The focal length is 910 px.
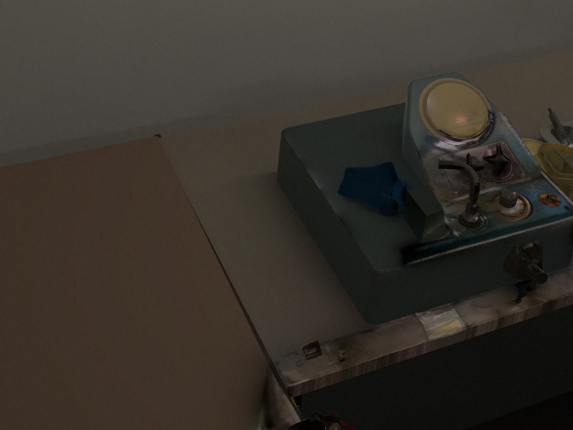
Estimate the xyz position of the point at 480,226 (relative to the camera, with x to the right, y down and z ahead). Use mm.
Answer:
(344, 20, 1601)

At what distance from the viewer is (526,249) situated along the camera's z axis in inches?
63.34

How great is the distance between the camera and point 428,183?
5.470ft

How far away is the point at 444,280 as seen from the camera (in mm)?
1584

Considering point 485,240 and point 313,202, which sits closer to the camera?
point 485,240

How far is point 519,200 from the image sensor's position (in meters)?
1.653

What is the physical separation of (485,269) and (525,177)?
0.714ft

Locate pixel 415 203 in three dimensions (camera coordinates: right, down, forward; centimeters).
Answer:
(22.0, -1.9, 155.1)

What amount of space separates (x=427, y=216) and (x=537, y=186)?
11.53 inches

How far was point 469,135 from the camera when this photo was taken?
1715 millimetres

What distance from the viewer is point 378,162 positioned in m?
1.732

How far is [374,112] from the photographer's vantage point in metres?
1.859

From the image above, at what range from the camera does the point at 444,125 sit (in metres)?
1.714

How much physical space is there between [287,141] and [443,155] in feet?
1.002

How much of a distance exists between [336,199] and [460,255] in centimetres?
24.6

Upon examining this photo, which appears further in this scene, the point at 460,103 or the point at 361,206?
the point at 460,103
